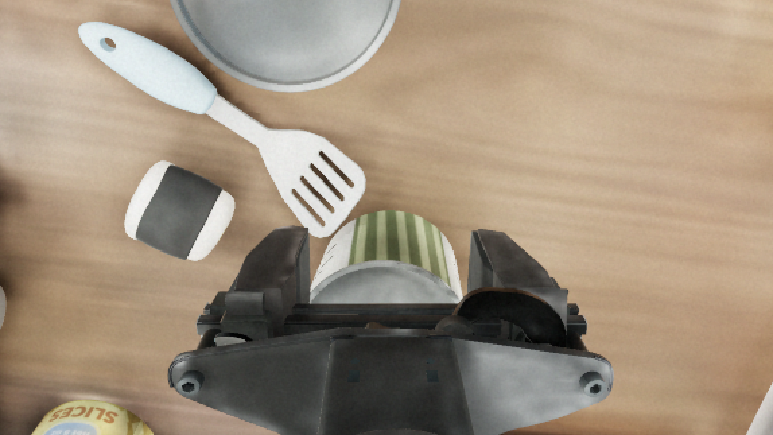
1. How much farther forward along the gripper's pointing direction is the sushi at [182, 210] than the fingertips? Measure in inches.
1.3 inches
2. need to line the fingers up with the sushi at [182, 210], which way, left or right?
Left
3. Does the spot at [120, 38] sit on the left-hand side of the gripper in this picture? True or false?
True
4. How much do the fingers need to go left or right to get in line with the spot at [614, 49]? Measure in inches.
Right: 3.6 inches
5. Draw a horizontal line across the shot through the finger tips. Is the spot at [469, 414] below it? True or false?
True
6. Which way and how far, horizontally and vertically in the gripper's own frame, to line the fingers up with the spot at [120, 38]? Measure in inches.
Left: 3.9 inches and up: 2.7 inches
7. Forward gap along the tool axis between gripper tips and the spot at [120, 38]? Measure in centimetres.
4.6 centimetres
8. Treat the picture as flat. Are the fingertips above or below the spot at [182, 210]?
Below
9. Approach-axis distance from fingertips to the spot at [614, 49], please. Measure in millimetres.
61 millimetres
